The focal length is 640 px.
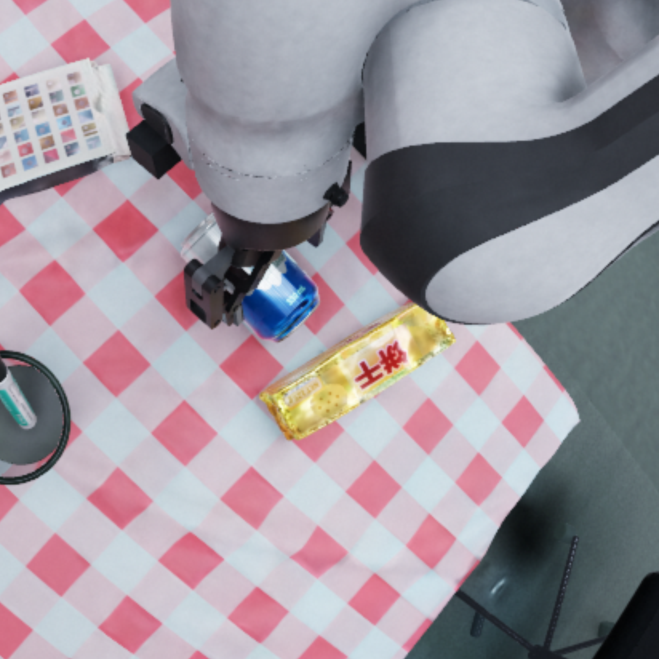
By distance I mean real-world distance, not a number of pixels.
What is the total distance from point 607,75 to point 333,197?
180 mm

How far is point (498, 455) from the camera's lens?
2.067 ft

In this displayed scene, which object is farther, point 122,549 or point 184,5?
point 122,549

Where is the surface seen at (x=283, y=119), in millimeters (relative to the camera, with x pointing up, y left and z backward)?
(87, 20, -256)

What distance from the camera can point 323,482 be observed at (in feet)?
1.85

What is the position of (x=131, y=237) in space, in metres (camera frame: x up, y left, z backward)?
(0.077, 0.165, -0.512)

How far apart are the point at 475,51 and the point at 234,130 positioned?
0.370 feet

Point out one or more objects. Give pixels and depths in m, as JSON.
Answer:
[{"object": "yellow snack package", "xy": [349, 367], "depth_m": 0.533}, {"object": "white card box", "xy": [26, 117], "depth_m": 0.483}]

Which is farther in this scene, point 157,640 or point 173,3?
point 157,640

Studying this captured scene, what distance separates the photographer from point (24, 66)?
0.49 meters

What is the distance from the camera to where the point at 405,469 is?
0.59 metres

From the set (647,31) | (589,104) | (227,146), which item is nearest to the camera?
(589,104)

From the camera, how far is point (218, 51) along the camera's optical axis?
0.731 ft

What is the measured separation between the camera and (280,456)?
553 mm

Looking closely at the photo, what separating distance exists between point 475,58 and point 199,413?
1.302 feet

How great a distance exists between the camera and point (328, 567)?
55.6 centimetres

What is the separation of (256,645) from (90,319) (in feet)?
1.05

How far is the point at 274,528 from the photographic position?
21.11 inches
